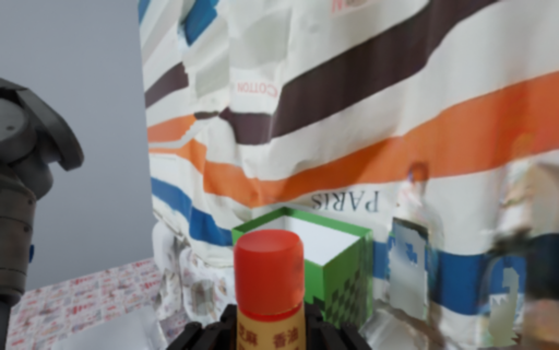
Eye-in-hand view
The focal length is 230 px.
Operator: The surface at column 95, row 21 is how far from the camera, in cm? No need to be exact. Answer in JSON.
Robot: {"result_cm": 139}
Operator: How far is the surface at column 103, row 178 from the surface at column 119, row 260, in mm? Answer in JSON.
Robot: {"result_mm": 577}
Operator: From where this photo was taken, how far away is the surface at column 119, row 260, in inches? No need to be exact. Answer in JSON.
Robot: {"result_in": 62}
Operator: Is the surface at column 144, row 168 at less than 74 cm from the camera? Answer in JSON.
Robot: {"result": false}
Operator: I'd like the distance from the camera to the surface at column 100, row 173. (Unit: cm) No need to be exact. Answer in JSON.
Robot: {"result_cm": 147}
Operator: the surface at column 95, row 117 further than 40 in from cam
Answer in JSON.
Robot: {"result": true}
